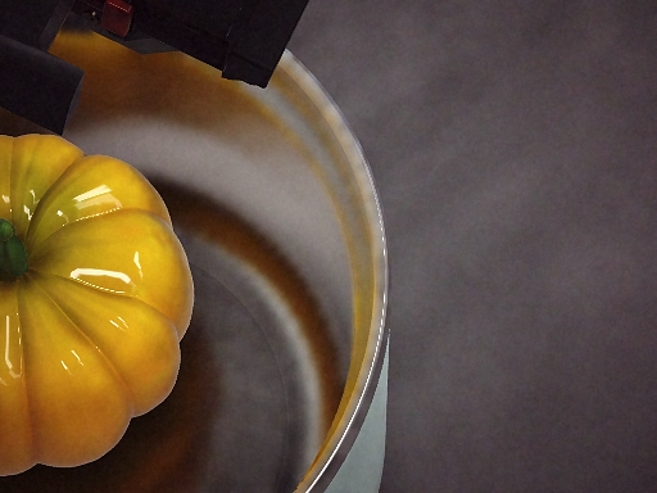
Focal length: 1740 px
Estimate depth: pixel (431, 14). Tell me briefly.
Roughly 49.3 cm from the viewpoint.

Is pixel (372, 215) further back in the scene than pixel (404, 280)? Answer yes or no.
No

What depth would a depth sensor at the camera report for pixel (217, 429)? Tell me briefly.
It's about 43.5 cm away.

Is pixel (643, 465) more distant from the camera than 30 cm? Answer yes or no.
Yes

Tell me the distance from the viewpoint to pixel (289, 288). Tell me briefly.
The camera is 45.0 cm from pixel (289, 288).

From this vantage point, how far off is pixel (154, 285)? Tell me briefly.
Estimated at 40.2 cm.

